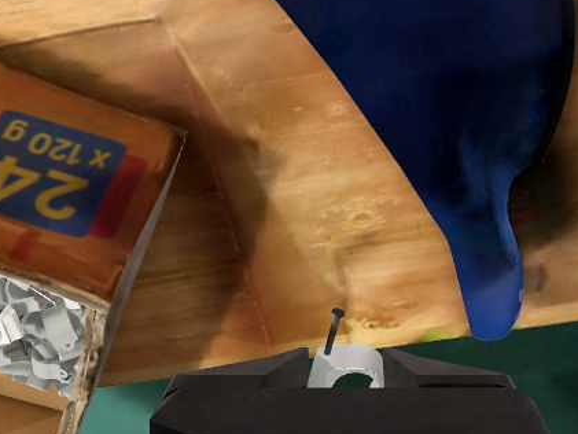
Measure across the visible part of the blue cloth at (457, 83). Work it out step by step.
Actual size ~ 9.7 cm
Edge pixels: (376, 132), (575, 12)
Size in the image = sqrt((575 - 376)**2 + (132 - 12)**2) = 232 px
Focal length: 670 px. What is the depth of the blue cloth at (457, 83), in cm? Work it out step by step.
Distance = focal length * actual size / size in the image = 670 * 9.7 / 232 = 28.0 cm
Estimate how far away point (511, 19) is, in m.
0.277
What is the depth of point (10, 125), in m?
0.259
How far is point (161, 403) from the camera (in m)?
0.124
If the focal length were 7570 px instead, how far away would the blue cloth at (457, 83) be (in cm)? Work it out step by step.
Distance = focal length * actual size / size in the image = 7570 * 9.7 / 232 = 316.5 cm
